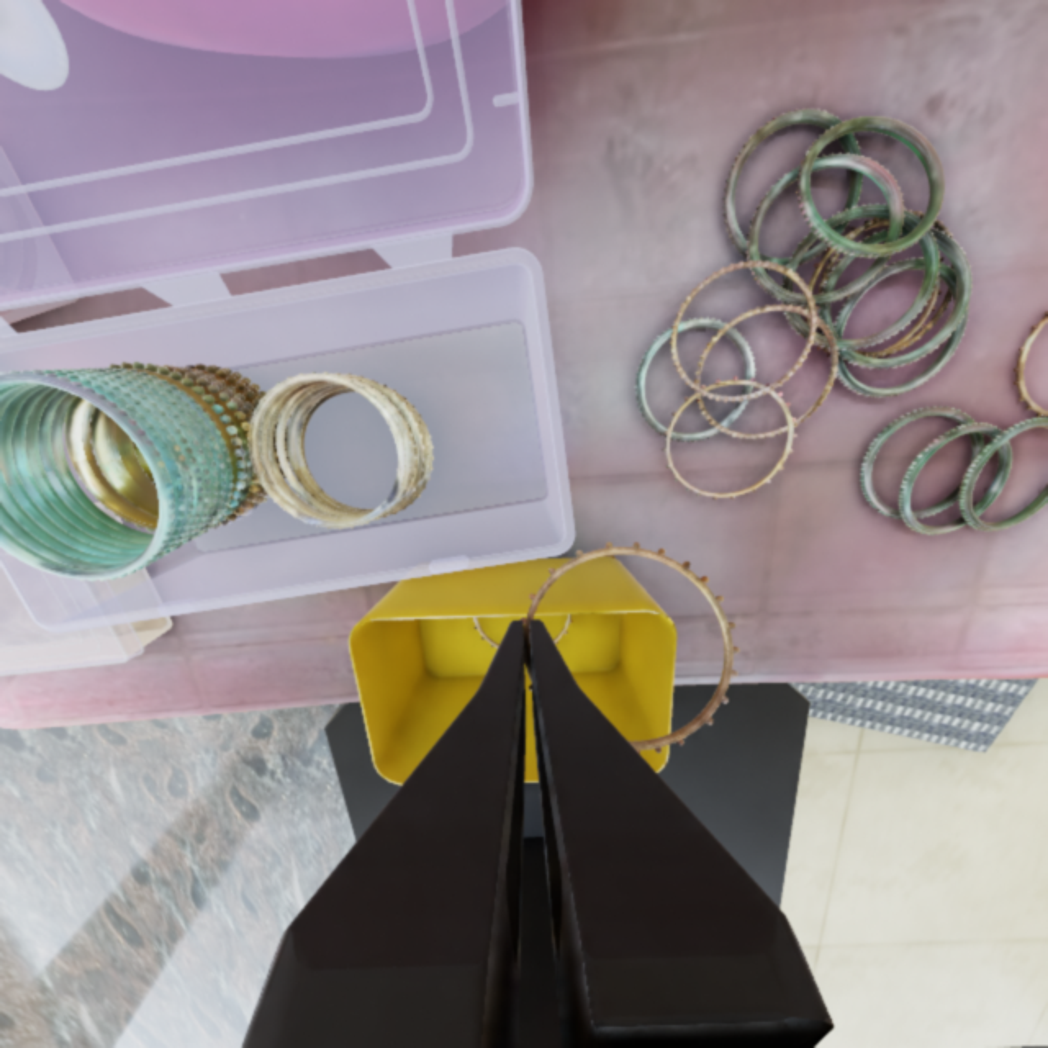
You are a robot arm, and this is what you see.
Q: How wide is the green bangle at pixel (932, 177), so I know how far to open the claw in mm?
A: 55
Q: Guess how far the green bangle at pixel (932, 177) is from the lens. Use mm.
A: 152
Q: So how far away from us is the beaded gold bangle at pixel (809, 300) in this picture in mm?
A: 161
